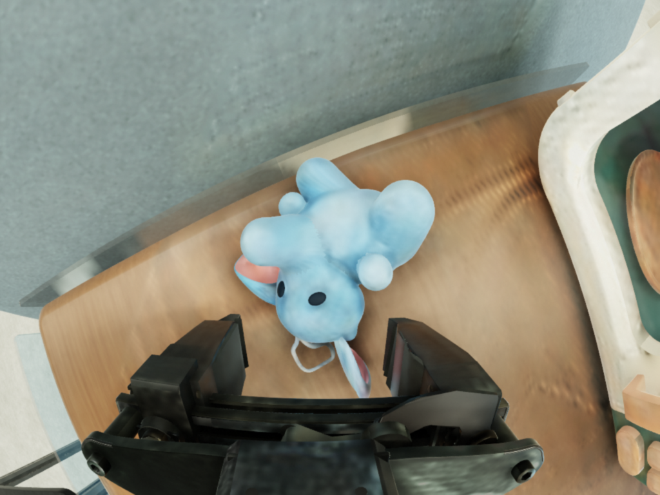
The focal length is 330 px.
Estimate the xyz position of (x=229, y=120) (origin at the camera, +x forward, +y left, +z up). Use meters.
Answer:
(0.133, 0.045, 0.057)

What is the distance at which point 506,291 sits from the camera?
133 millimetres

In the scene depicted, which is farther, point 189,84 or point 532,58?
point 532,58

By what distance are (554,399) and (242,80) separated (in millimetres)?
208

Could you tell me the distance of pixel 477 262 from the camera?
13.5 cm

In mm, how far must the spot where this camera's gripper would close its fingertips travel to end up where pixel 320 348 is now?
22

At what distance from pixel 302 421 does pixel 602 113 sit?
5.12 inches

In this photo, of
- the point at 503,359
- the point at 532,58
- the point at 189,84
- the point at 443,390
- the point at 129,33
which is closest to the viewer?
the point at 443,390

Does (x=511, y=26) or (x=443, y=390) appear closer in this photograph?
(x=443, y=390)

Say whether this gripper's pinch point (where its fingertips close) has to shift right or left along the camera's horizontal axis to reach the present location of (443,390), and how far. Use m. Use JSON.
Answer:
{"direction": "right", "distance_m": 0.026}

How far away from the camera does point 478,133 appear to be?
144mm

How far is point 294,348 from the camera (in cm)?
12.0

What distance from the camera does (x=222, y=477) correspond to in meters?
0.04

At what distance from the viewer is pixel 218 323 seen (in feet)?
0.32

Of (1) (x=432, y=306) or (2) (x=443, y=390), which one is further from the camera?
(1) (x=432, y=306)

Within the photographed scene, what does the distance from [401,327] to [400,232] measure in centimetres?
3.1

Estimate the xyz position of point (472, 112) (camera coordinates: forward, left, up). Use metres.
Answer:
(0.149, -0.074, 0.071)

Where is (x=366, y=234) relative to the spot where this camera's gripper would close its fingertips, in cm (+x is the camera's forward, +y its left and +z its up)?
(-1.0, -1.6, 3.3)

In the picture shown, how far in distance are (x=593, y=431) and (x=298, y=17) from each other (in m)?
0.25

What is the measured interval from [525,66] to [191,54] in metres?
0.21

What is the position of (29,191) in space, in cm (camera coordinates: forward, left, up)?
(10.1, 13.5, 2.5)

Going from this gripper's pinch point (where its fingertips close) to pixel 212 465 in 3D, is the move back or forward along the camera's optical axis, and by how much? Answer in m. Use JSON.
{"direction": "back", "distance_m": 0.066}

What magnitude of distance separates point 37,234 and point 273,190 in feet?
0.43

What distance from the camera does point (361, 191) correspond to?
0.11 m

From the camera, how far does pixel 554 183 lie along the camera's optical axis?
11.7 cm

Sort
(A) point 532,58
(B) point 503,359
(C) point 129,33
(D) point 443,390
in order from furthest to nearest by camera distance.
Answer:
(A) point 532,58 → (B) point 503,359 → (C) point 129,33 → (D) point 443,390

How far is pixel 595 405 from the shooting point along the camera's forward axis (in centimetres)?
12.2
